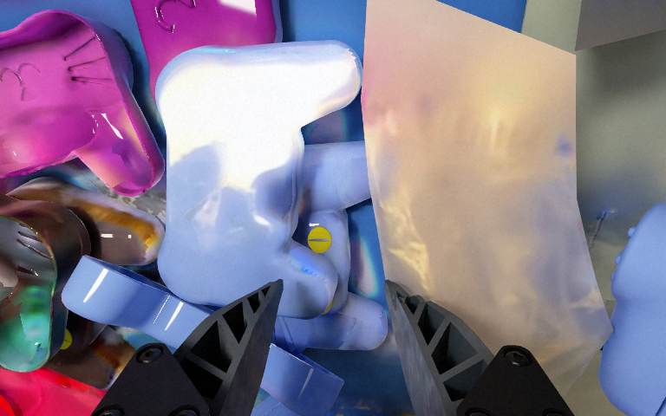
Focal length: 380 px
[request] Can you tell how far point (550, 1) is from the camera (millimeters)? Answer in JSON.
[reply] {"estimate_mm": 171}
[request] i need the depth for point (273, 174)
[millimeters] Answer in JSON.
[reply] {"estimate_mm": 153}
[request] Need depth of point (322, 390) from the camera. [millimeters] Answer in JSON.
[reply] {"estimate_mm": 160}
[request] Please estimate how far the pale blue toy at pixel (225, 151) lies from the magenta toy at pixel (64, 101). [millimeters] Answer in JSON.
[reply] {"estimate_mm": 103}
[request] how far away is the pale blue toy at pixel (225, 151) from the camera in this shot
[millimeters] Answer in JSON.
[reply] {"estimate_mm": 149}
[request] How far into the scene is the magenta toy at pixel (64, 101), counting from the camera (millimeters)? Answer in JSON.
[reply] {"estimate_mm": 187}
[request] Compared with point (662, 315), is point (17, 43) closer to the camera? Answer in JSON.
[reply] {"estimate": false}
